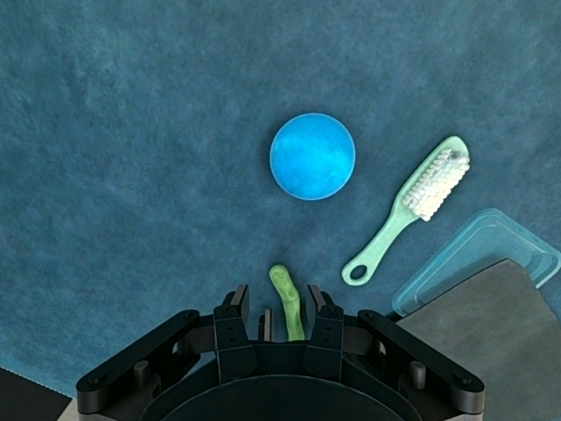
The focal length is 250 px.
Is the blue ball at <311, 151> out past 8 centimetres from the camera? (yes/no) yes
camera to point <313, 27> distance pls 19.0 centimetres from the camera.
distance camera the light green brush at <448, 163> The depth is 20.6 centimetres.
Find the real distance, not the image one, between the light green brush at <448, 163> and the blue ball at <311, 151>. Close to 12.5 centimetres.
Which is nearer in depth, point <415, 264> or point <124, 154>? I'd say point <124, 154>.
